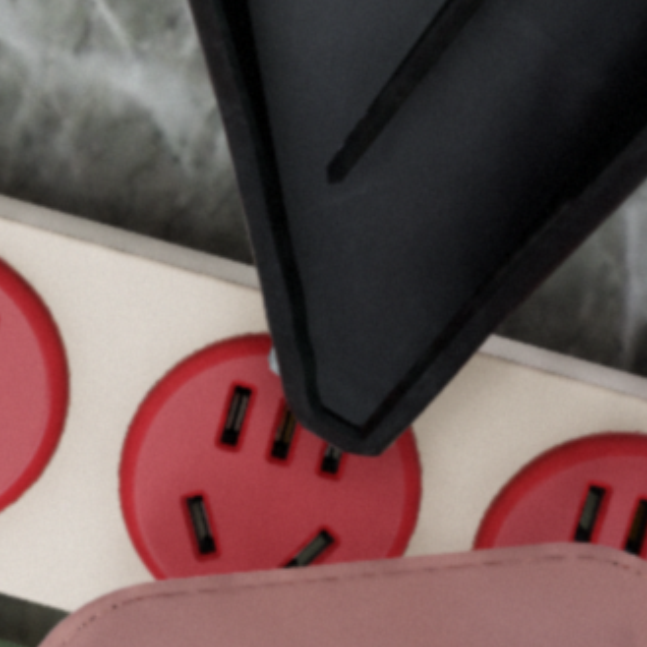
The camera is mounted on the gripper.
Distance of the spot at column 349, row 469 from the lens? Use a full sentence.
Answer: The spot at column 349, row 469 appears at a camera distance of 21.3 cm.
Camera-to-spot at column 99, row 209 range? Use a full sentence.
Answer: From the lens, the spot at column 99, row 209 is about 24.2 cm away.
What depth would a depth sensor at the camera report for the spot at column 85, row 559? Use a full sentence.
Answer: From where the picture was taken, the spot at column 85, row 559 is about 21.7 cm away.
What is the distance between the camera and the spot at column 38, row 598? Use a full sentence.
Answer: The depth at the spot at column 38, row 598 is 21.8 cm.
the depth at the spot at column 502, row 583? Use a full sentence.
Answer: From where the picture was taken, the spot at column 502, row 583 is about 10.7 cm away.
